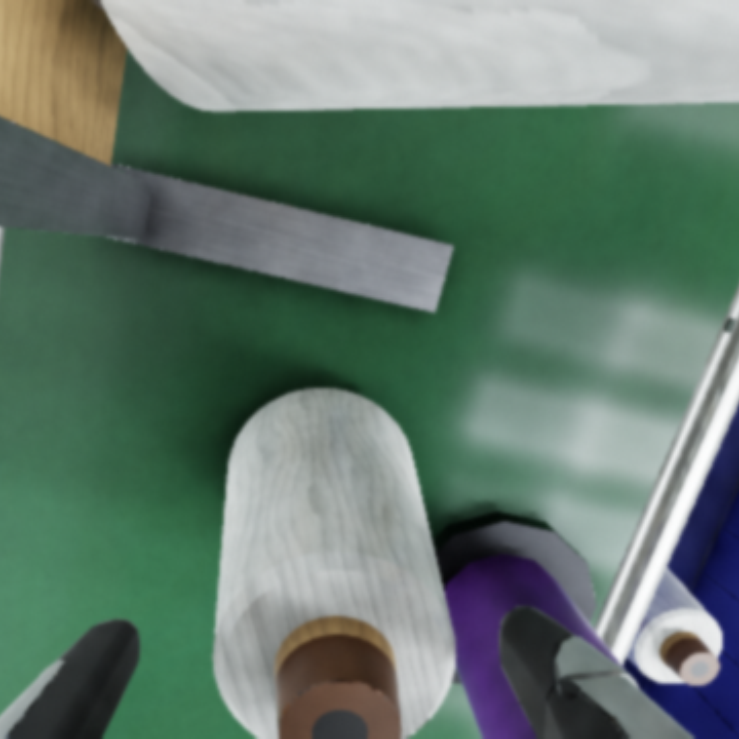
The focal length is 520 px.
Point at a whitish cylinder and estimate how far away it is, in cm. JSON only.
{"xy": [331, 467], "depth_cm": 14.9}
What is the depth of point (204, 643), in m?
0.25
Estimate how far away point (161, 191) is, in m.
0.19
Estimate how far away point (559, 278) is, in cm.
21.2
